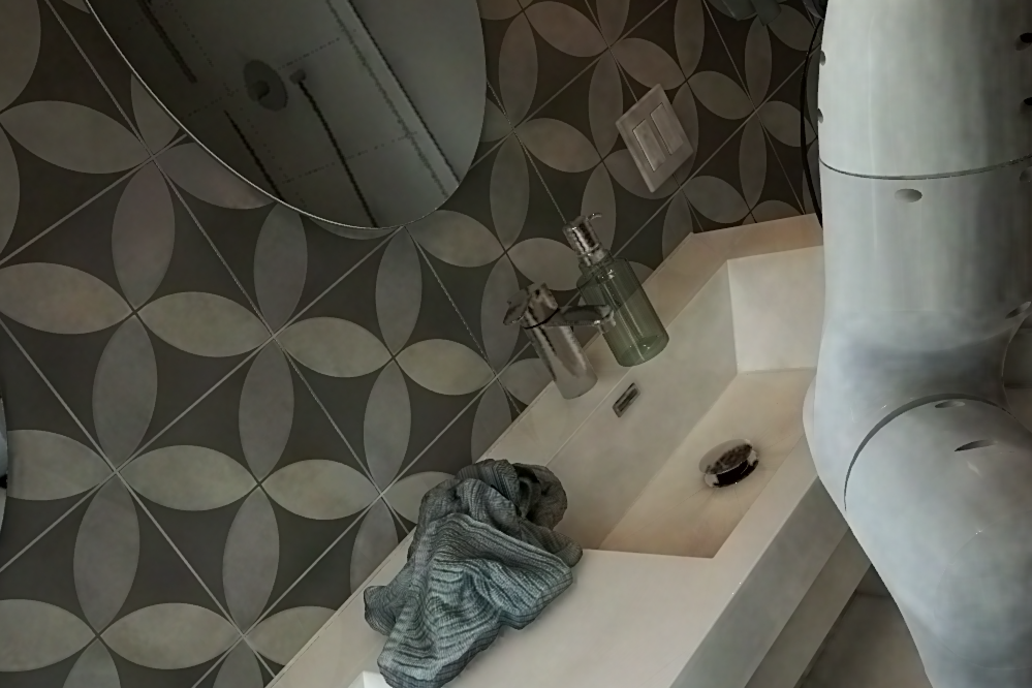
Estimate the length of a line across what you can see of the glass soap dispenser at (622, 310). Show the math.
Actual span ≈ 19.7 cm
Opposite edges: (572, 219), (649, 360)
Apparent span = √((649 - 572)² + (360 - 219)²) = 161 px
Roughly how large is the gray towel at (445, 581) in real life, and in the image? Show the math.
Actual span ≈ 24.5 cm
Opposite edges: (377, 631), (566, 494)
Apparent span = √((566 - 377)² + (631 - 494)²) = 233 px
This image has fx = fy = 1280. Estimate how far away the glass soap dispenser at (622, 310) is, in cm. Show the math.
Distance from the camera = focal length · actual span / apparent span = 1280 · 19.7 / 161 = 156.6 cm
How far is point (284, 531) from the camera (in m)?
1.383
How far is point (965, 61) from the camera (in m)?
0.575
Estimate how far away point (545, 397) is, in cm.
162.9
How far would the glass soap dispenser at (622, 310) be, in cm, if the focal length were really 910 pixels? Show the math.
Distance from the camera = focal length · actual span / apparent span = 910 · 19.7 / 161 = 111.3 cm
